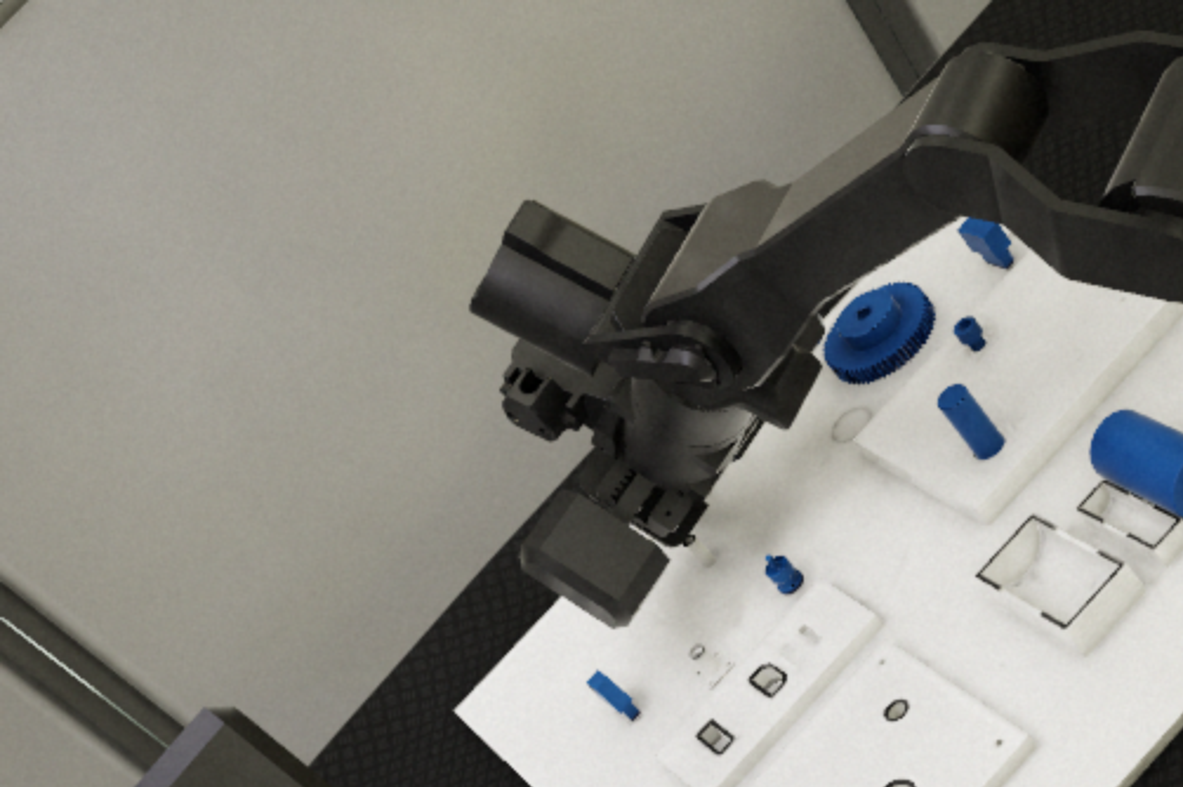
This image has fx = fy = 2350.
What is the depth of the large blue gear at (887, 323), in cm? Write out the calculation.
Actual size ≈ 6.2 cm
Endpoints: (836, 374), (921, 290)
Size in the image = √((921 − 836)² + (374 − 290)²) = 120 px
Depth = focal length × actual size ÷ size in the image = 2350 × 6.2 ÷ 120 = 121.4 cm
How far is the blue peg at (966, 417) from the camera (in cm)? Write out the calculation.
Actual size ≈ 4.0 cm
Endpoints: (945, 389), (995, 454)
Size in the image = √((995 − 945)² + (454 − 389)²) = 82 px
Depth = focal length × actual size ÷ size in the image = 2350 × 4.0 ÷ 82 = 114.6 cm
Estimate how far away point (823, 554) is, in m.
1.15
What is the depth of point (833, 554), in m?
1.14
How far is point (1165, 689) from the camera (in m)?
0.97
